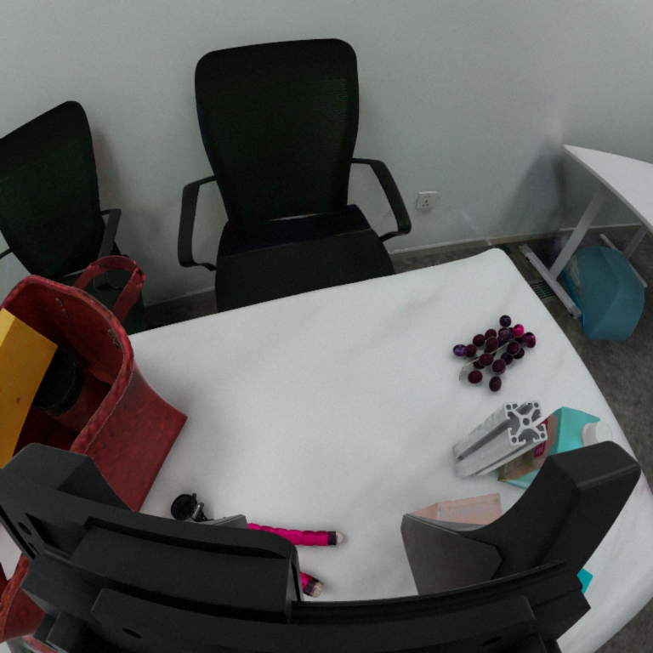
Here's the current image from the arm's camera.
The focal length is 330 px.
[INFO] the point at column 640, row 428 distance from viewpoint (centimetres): 101
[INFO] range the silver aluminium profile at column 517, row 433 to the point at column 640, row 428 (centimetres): 157
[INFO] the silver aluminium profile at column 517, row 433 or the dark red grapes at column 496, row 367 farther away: dark red grapes
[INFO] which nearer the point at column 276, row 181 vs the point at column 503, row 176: point at column 276, row 181
